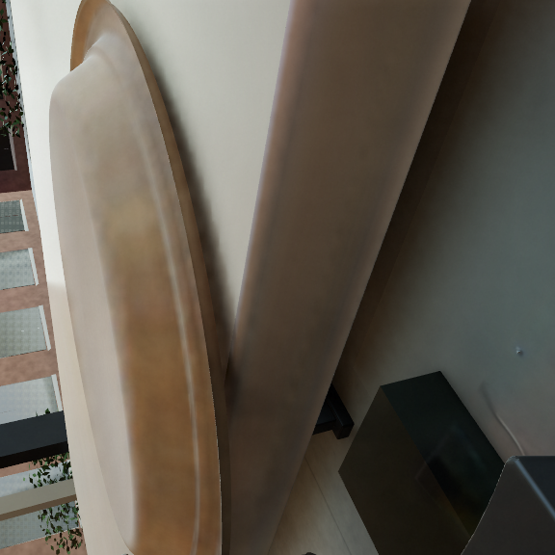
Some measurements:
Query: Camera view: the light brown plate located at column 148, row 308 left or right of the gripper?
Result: Left.
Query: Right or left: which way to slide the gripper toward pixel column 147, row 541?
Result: Left.
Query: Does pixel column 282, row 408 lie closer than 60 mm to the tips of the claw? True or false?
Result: True.
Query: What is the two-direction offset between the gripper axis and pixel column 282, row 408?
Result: Right 17 mm, then up 30 mm.
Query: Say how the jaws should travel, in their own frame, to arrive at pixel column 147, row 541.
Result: Left 22 mm, then down 21 mm, then forward 28 mm.
